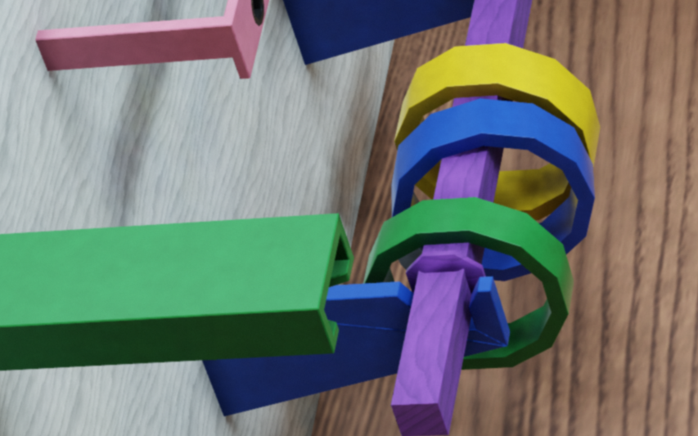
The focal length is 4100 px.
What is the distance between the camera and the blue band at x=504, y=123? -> ~1.2 meters
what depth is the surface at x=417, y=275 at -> ~1.2 meters
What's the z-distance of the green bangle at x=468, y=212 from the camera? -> ~1.2 meters
